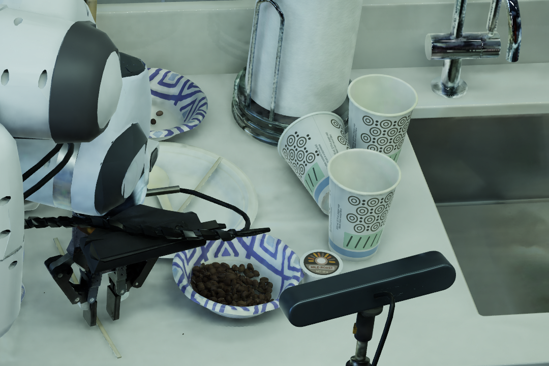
* **the paper cup at x=371, y=178 physical width (centimeters):** 7
* **the paper cup at x=371, y=178 span (centimeters):** 13
